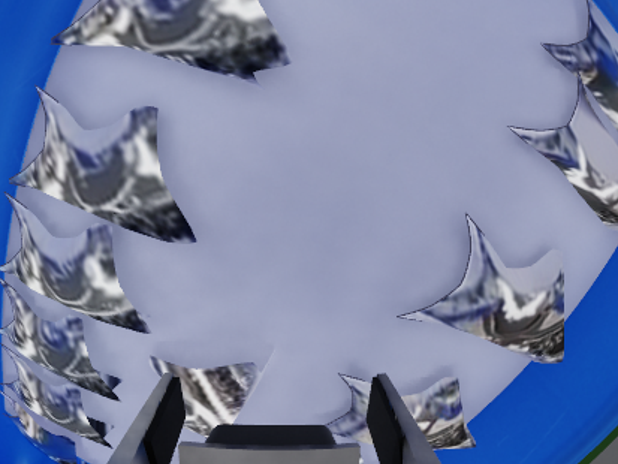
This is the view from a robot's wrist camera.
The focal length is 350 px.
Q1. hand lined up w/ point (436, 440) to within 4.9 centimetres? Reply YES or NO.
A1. NO

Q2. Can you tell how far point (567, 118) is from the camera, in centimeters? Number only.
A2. 12.8

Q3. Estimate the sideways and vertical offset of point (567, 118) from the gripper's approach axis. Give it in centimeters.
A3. right 15.3, up 13.2

